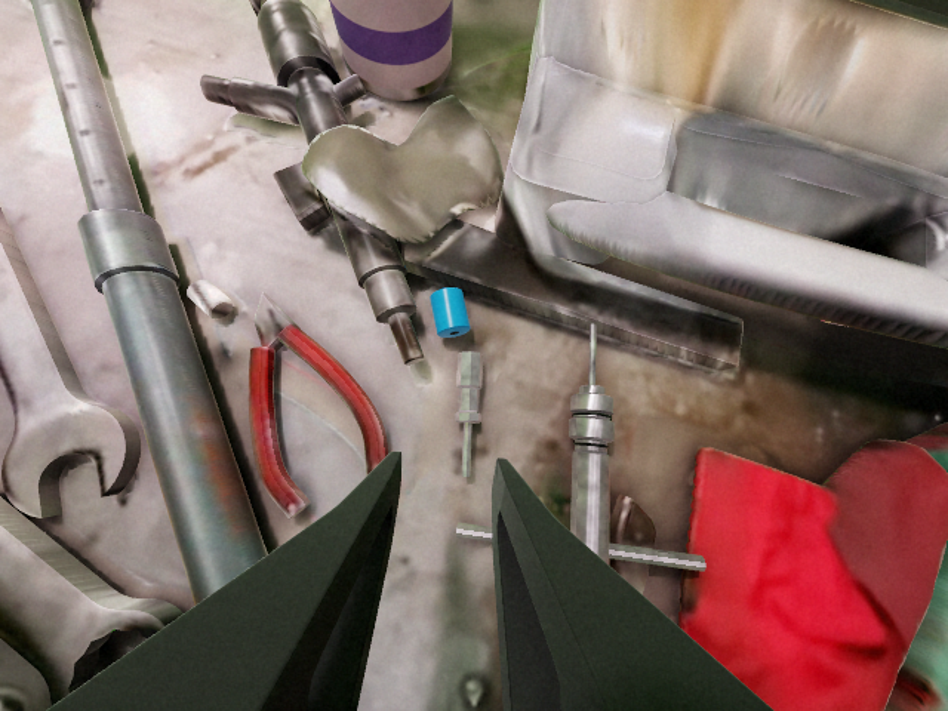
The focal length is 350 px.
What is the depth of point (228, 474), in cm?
14.1
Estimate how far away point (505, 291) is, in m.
0.18
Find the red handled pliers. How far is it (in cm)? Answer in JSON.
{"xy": [265, 445], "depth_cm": 15.4}
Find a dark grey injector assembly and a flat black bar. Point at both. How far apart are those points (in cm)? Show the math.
Dark grey injector assembly: at (279, 25), depth ≈ 17.6 cm
Flat black bar: at (713, 329), depth ≈ 18.1 cm
Gap in the image plane ≈ 26.8 cm
Depth gap = 18.1 - 17.6 = 0.5 cm
Distance = √(gap in the image plane² + depth gap²) = √(26.8² + 0.5²) = 26.8 cm
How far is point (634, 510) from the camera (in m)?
0.16
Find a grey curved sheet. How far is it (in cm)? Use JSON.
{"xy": [443, 153], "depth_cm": 18.3}
